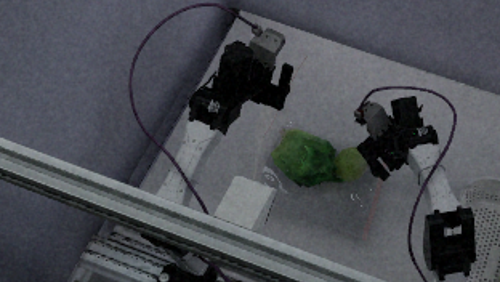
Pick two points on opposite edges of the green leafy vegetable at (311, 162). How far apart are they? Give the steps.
Physical size ≈ 15.6 cm
Edge pixels: (275, 148), (334, 171)
Size in pixels = √((334 − 275)² + (171 − 148)²) = 63 px
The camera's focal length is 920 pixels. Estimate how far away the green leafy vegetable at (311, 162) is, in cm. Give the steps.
Distance from the camera = focal length × physical size ÷ size in pixels = 920 × 15.6 ÷ 63 = 227.8 cm
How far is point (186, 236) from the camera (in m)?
1.099
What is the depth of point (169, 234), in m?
1.108
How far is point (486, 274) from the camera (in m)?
2.150
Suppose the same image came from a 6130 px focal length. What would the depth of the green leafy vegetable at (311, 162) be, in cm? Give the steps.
Distance from the camera = focal length × physical size ÷ size in pixels = 6130 × 15.6 ÷ 63 = 1517.9 cm
